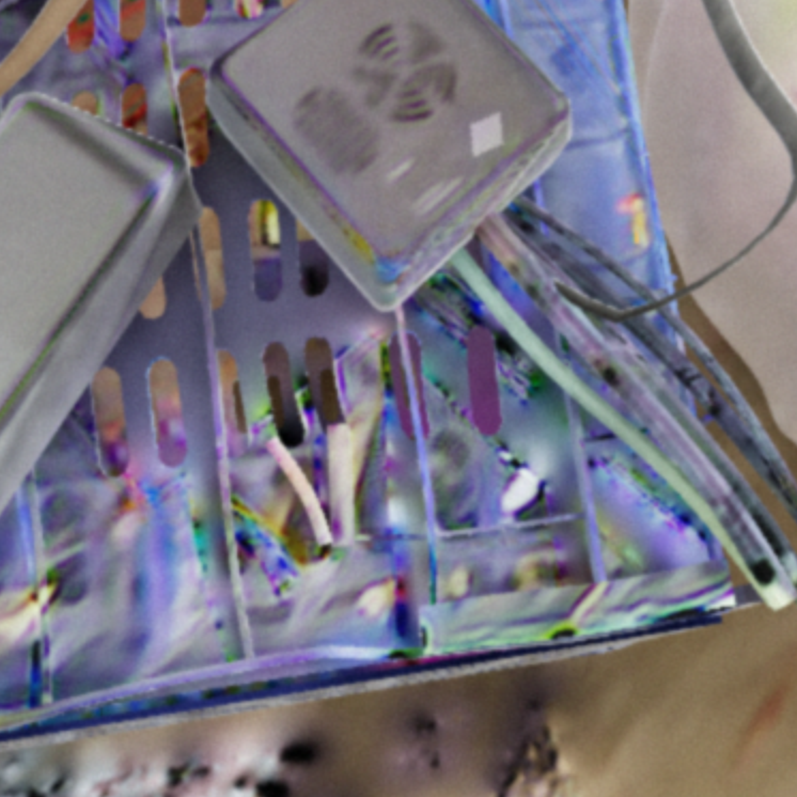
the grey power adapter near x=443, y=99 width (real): 7.9 centimetres
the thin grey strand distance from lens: 44.2 centimetres
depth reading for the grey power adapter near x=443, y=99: 40.5 centimetres
